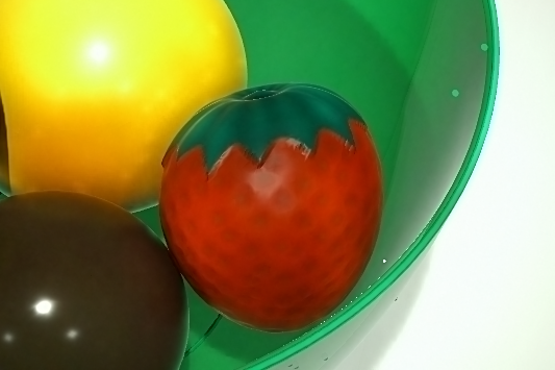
**Question:** How wide is the small red fruit @ 260,257, so I know how far to open the claw? (in inches)
**Answer:** 1.6 in

**Question:** the depth at the small red fruit @ 260,257? (in inches)
**Answer:** 10.9 in

